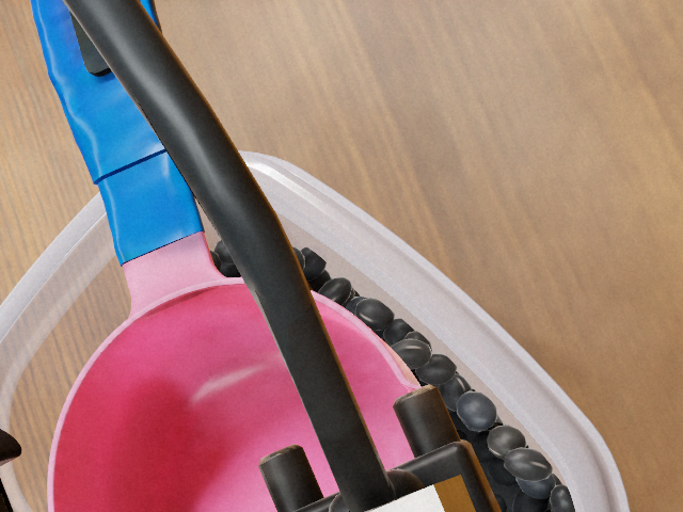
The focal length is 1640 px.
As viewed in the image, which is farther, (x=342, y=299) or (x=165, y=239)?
(x=342, y=299)

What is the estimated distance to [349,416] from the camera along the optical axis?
0.163 m

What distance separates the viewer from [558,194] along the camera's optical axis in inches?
17.21

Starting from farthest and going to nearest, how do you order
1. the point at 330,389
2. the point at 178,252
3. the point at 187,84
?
the point at 178,252 > the point at 330,389 > the point at 187,84

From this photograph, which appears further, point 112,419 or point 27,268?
point 27,268

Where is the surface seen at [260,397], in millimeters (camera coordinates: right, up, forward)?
(-16, -28, 330)

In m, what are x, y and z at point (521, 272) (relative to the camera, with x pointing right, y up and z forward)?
(0.048, -0.004, 0.436)

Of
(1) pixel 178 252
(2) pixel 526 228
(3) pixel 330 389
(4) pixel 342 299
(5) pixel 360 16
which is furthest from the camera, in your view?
(5) pixel 360 16

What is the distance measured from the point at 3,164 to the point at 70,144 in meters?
0.023

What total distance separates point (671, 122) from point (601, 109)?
0.063ft

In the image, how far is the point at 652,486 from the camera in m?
0.412

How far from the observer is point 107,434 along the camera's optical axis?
0.321 m

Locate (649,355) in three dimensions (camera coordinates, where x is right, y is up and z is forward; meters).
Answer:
(0.079, -0.026, 0.420)

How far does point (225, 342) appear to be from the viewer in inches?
12.90

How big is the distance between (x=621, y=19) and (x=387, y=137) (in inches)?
2.81

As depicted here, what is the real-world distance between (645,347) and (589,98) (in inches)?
2.74

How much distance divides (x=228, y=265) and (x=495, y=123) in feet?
0.273

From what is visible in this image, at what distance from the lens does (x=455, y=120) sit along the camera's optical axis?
452 millimetres

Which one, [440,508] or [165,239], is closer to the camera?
[440,508]

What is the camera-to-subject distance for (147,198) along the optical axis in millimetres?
310

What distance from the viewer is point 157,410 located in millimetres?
330

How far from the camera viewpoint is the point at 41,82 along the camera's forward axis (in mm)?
499

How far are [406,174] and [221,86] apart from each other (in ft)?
0.212
